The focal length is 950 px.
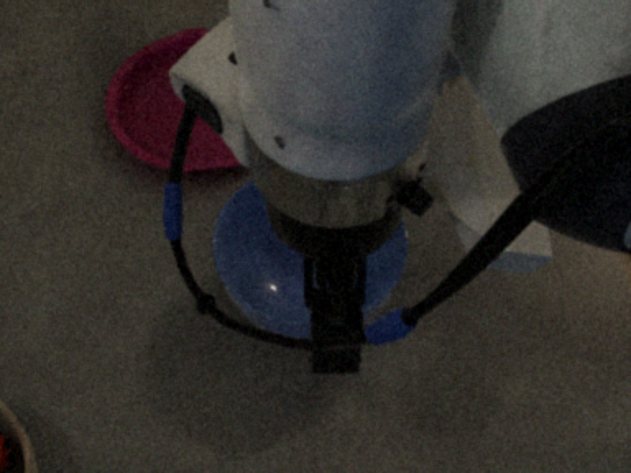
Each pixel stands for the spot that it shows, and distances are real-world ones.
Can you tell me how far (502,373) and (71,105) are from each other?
467mm

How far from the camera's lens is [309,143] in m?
0.390

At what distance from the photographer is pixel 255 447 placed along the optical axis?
0.706 meters

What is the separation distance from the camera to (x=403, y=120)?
0.390 m

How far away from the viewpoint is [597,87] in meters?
0.319

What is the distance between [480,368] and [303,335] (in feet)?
0.489

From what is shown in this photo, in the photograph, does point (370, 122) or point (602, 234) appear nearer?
point (602, 234)

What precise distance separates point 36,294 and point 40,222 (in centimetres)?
7.3

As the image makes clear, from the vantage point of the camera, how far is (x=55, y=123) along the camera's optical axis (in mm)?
882

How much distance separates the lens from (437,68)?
371 mm

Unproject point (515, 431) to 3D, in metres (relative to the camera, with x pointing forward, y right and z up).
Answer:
(0.716, 0.150, -0.147)

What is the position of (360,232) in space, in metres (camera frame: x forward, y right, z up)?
(0.470, 0.022, 0.002)

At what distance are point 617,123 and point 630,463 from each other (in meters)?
0.470

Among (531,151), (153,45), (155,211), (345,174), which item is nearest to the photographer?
(531,151)

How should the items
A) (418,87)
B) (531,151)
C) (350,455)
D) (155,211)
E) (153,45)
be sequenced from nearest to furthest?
(531,151)
(418,87)
(350,455)
(155,211)
(153,45)

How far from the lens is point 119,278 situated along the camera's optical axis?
0.788 meters

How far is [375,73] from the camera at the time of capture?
1.119 feet

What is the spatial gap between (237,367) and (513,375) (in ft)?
0.708

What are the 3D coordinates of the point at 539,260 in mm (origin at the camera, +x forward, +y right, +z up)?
(452, 107, -11)

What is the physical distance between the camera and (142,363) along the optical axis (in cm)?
74.4

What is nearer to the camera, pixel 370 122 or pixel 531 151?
pixel 531 151

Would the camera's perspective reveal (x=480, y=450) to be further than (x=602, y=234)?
Yes

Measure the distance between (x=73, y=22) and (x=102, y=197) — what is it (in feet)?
0.751
